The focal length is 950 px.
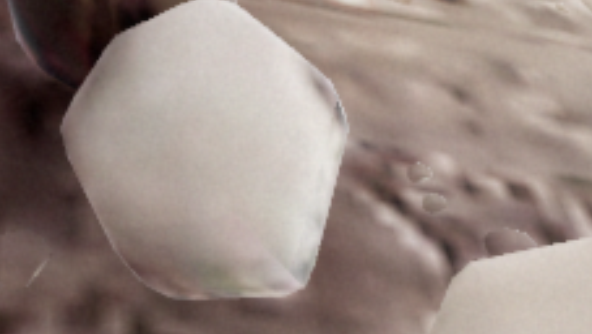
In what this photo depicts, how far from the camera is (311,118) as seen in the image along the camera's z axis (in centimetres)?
20.7

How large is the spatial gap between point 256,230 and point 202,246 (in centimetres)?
1.3

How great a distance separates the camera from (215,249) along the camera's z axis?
0.193 m

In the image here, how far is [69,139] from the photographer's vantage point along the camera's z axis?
229mm

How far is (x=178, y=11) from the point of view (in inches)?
8.97

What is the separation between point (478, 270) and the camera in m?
0.216

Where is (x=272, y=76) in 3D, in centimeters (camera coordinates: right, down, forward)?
(-0.5, -1.9, 20.5)

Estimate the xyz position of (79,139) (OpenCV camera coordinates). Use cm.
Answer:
(-5.1, -0.7, 22.1)

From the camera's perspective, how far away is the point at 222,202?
18.9cm

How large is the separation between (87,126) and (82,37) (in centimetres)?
5.2

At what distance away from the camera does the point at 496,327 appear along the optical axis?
19.7cm

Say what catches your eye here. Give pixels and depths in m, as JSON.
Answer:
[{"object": "loose round stone", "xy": [230, 147], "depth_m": 0.195}]

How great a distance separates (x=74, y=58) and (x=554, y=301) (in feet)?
0.485

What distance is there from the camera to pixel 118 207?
203 millimetres
